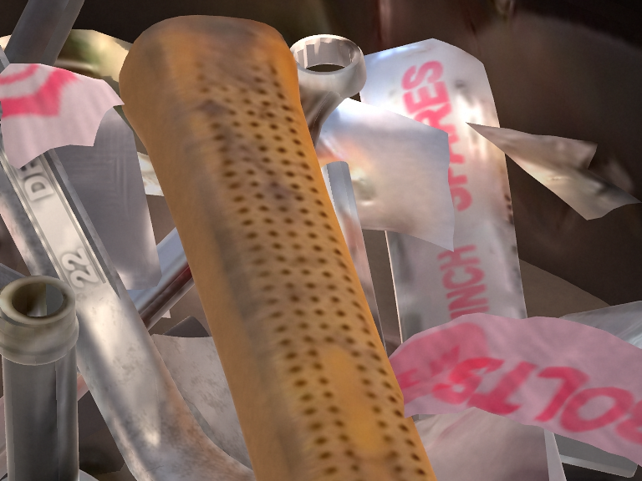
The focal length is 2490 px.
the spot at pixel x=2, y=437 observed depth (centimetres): 53.6
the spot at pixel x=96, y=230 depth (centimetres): 54.7
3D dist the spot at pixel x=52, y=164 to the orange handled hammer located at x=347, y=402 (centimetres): 8.9
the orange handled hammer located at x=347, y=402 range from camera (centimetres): 48.9
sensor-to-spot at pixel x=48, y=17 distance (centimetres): 57.4
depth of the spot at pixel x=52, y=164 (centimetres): 53.1
